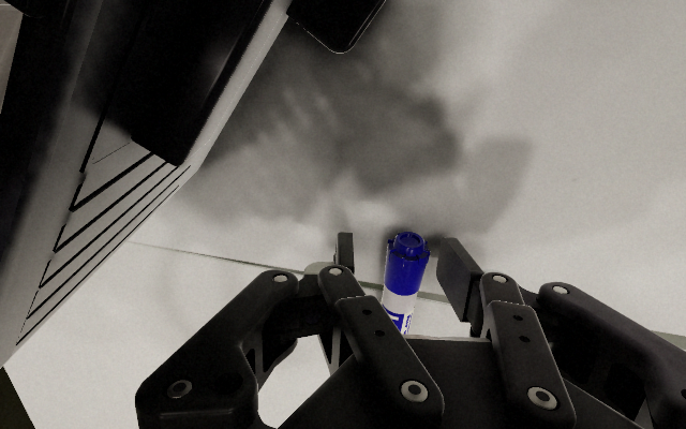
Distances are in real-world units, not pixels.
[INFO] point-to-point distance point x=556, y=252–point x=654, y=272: 0.054m
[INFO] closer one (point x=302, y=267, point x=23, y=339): Point x=23, y=339
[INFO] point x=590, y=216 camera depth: 0.164m
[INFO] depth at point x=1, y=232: 0.038m
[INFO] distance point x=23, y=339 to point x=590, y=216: 0.205m
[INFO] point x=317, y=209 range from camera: 0.168m
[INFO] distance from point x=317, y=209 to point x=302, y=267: 0.038m
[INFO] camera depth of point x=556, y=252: 0.176m
